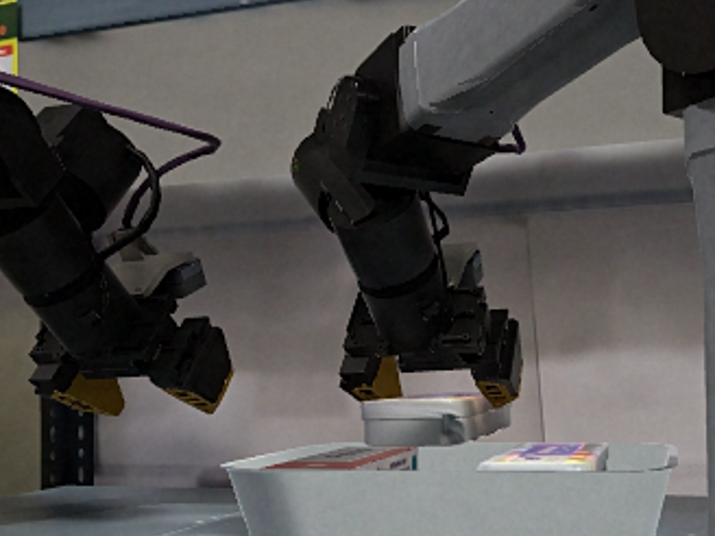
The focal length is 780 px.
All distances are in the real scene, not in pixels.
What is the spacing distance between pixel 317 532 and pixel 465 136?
29.2 centimetres

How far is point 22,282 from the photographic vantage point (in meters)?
0.55

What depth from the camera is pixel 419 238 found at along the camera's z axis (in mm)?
494

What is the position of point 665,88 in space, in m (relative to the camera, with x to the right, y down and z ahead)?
(0.105, -0.062, 0.261)

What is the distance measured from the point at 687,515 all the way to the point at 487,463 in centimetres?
23.0

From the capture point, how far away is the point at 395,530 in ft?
1.71

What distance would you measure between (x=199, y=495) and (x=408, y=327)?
1.460ft

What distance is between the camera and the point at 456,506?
0.50 m

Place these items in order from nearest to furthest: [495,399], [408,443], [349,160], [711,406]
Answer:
1. [711,406]
2. [349,160]
3. [408,443]
4. [495,399]

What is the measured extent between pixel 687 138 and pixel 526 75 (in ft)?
0.43

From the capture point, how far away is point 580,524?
0.47 m

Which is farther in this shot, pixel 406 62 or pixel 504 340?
pixel 504 340

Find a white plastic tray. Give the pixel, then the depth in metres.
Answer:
(561, 528), 0.478 metres

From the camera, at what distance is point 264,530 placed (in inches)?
22.08

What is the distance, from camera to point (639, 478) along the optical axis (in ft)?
1.51

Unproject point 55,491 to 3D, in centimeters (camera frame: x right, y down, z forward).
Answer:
(-34.1, 26.0, 95.3)

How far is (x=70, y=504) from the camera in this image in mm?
846

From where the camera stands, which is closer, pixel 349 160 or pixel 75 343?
pixel 349 160
